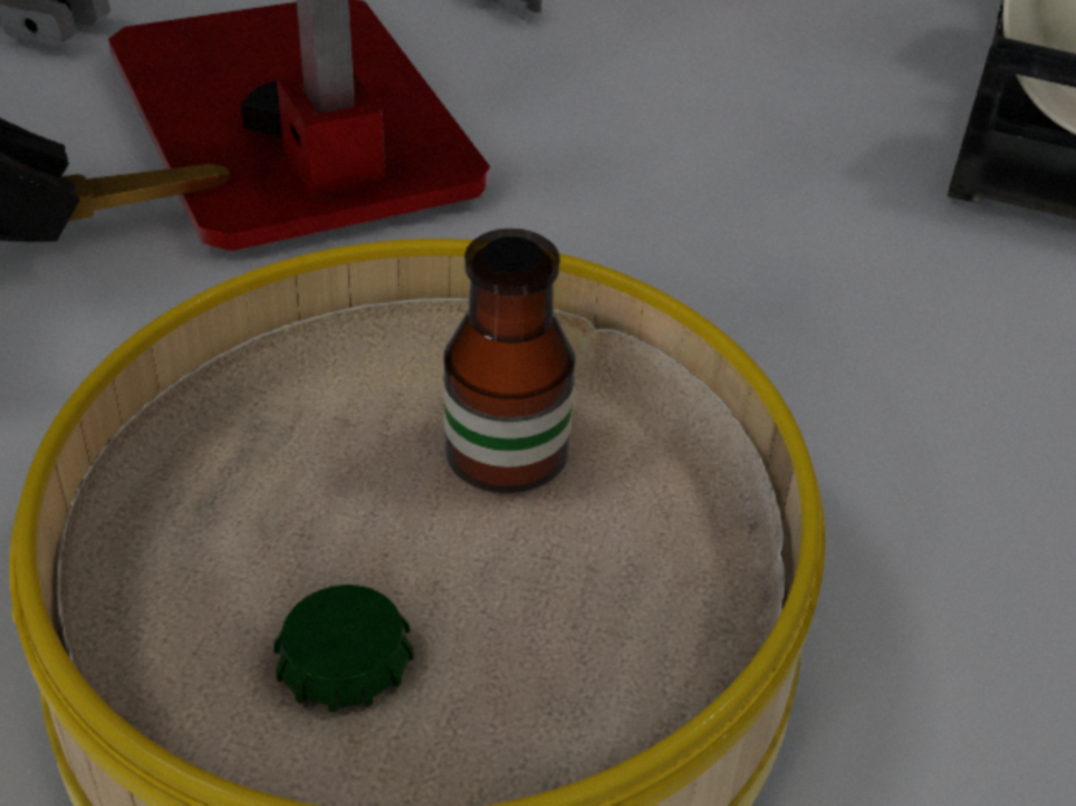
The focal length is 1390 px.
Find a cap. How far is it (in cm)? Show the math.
Pixel: (333, 662)
Edges: (280, 656), (405, 638)
Size in pixels = sqrt((405 - 280)^2 + (656 - 638)^2) = 126 px
Actual size: about 3.1 cm
Depth = focal length * actual size / size in pixels = 1390 * 3.1 / 126 = 34.2 cm
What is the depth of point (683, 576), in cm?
39.8
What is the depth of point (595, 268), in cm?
44.4
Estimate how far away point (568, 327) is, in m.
0.46
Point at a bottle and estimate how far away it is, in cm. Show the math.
Pixel: (530, 429)
Edges: (444, 361), (575, 361)
Size in pixels = 575 - 444 = 131 px
Actual size: about 3.7 cm
Depth = focal length * actual size / size in pixels = 1390 * 3.7 / 131 = 39.3 cm
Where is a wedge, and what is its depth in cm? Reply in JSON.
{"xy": [113, 197], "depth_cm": 52.7}
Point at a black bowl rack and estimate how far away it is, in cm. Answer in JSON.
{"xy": [1010, 140], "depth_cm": 59.1}
